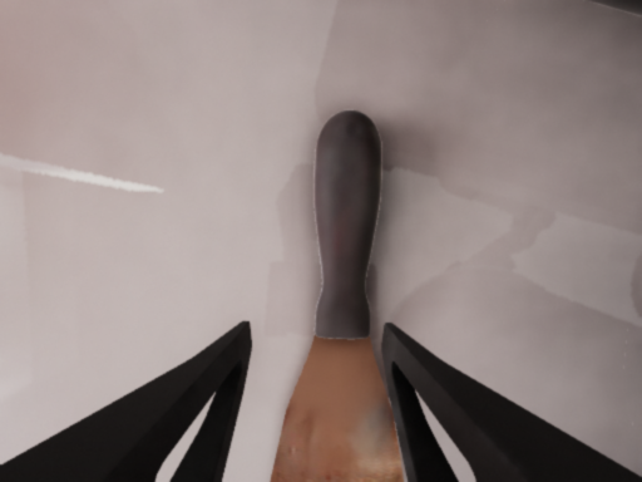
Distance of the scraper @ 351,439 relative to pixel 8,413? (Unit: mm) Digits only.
194
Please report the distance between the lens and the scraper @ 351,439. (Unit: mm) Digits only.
144
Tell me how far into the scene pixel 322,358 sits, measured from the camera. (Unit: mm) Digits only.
138
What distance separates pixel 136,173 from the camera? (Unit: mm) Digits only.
139
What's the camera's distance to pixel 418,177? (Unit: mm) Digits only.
138
